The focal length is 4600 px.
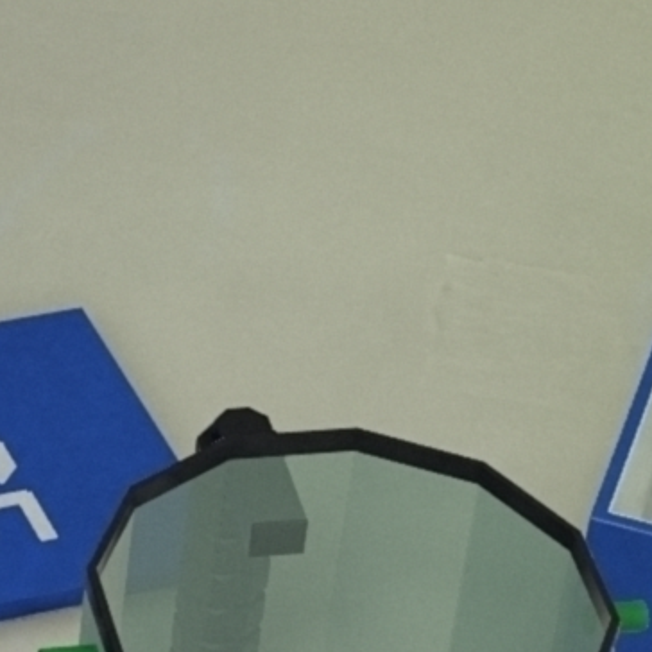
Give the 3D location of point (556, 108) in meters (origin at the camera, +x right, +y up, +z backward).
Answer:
(0.063, 0.059, -1.260)

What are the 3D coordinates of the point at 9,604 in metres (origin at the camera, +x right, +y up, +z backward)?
(-0.073, -0.064, -1.061)

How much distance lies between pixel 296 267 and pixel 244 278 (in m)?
0.015

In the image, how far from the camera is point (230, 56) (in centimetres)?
126.2

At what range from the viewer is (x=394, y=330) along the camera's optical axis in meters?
1.172

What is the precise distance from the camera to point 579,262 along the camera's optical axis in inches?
47.42

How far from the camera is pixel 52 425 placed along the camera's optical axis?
111.4 cm

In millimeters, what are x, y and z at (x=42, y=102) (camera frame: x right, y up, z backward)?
(-76, 60, -1234)

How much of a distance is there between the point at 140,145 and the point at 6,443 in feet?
0.466

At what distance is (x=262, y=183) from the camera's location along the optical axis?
3.989 feet

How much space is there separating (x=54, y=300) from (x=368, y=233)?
0.090 m

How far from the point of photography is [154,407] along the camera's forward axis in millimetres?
1135

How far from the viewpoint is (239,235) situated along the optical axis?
1.196m

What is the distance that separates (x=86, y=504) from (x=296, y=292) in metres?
0.113

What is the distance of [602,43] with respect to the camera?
128.8cm

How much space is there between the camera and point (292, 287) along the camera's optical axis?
3.875 ft

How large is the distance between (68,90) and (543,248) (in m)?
0.137
